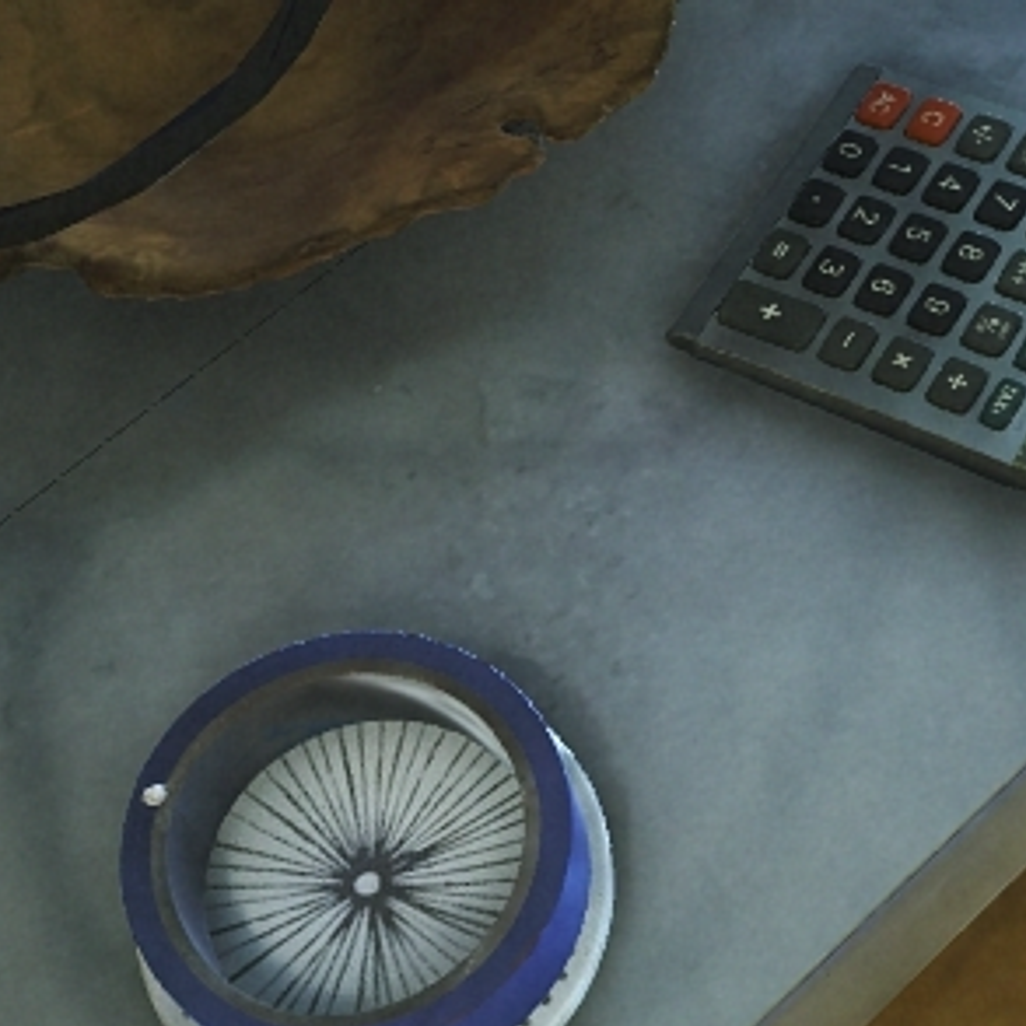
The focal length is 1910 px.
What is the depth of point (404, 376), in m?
0.483
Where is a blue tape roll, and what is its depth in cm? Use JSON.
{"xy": [428, 681], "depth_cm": 40.3}
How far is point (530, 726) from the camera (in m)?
0.395
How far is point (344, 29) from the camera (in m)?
0.528
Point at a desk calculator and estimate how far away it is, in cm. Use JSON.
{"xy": [912, 222], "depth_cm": 46.6}
